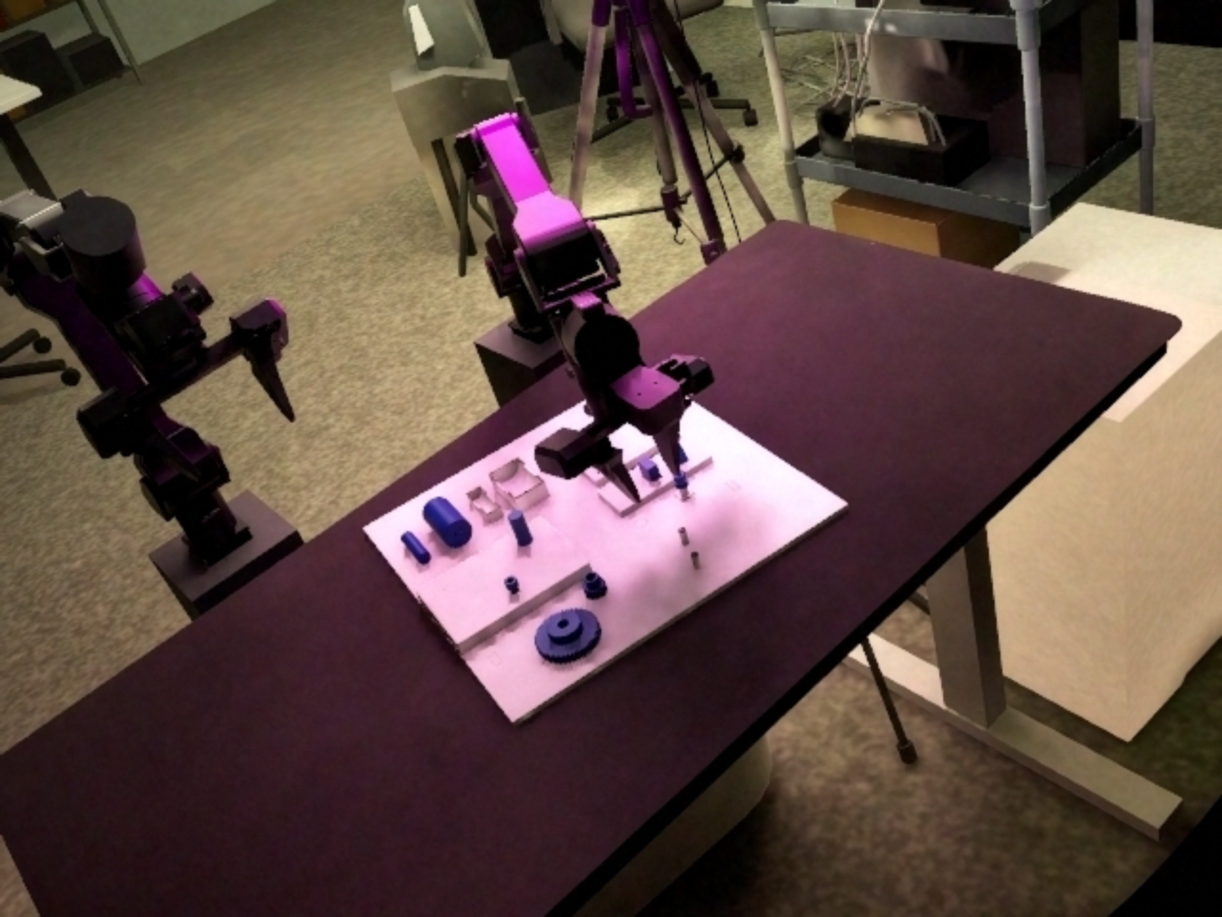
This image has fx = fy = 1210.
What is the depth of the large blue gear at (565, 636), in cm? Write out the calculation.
Actual span ≈ 6.1 cm
Edges: (536, 646), (599, 625)
Span in pixels = √((599 - 536)² + (646 - 625)²) = 66 px
Depth = focal length · actual span / span in pixels = 1210 · 6.1 / 66 = 111.8 cm
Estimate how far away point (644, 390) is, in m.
1.09
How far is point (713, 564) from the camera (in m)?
1.15
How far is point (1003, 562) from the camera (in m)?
1.79
